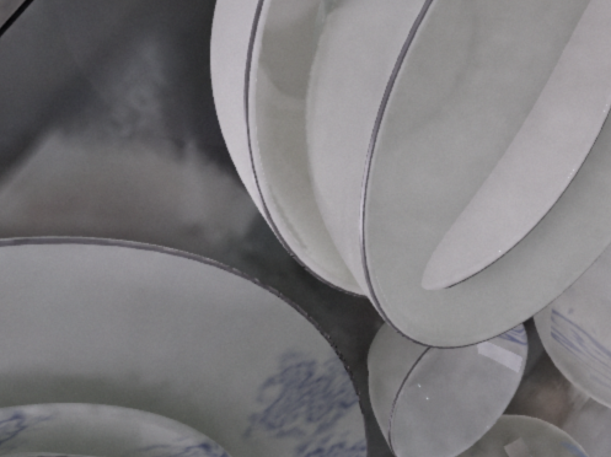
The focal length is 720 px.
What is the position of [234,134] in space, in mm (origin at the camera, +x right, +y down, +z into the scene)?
(-15, -19, 147)

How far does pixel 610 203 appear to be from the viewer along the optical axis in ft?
0.677

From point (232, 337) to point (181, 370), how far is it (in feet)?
0.059

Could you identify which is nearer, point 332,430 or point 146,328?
point 146,328

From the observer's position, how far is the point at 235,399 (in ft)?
0.750

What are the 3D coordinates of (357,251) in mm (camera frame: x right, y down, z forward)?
(10, 4, 138)

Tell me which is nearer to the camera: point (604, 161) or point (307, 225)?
point (307, 225)

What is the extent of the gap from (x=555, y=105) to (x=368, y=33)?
0.103m

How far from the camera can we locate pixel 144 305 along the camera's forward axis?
189 mm

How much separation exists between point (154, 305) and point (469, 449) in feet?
0.566

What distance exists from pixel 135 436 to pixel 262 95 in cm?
10.3

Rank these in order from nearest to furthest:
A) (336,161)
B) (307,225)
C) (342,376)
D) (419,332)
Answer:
(336,161) < (419,332) < (307,225) < (342,376)

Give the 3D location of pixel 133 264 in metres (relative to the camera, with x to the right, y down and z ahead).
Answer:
(-0.043, 0.009, 0.179)

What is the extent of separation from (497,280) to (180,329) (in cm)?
8.9

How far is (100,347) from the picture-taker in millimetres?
191

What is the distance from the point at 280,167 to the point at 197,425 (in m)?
0.091

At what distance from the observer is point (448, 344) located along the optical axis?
17.4cm

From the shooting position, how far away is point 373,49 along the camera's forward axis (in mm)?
124

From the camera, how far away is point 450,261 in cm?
19.9

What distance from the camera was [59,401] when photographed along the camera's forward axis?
0.201 meters

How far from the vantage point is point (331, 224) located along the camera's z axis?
14.9cm

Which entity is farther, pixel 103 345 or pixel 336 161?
pixel 103 345

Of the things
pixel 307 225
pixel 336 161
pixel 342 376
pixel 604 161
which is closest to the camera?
pixel 336 161
